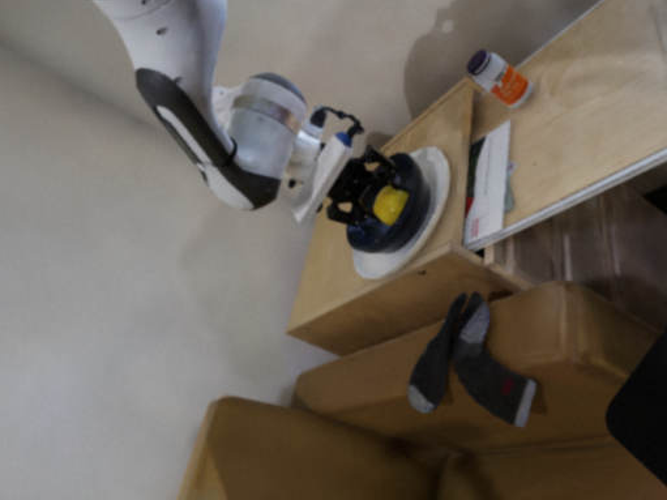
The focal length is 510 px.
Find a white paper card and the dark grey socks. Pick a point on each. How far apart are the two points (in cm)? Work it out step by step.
White paper card: pixel (483, 225), depth ≈ 76.2 cm
Dark grey socks: pixel (496, 389), depth ≈ 62.0 cm
Offset across the image ≈ 20.6 cm
Depth offset = 76.2 - 62.0 = 14.2 cm
Straight-line distance = √(offset across the image² + depth offset²) = √(20.6² + 14.2²) = 25.0 cm
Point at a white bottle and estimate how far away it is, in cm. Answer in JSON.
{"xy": [509, 80], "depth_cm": 79.8}
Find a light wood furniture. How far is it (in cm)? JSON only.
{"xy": [597, 119], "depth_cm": 66.4}
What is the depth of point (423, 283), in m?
0.848
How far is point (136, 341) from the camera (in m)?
1.171
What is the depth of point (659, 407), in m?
0.401
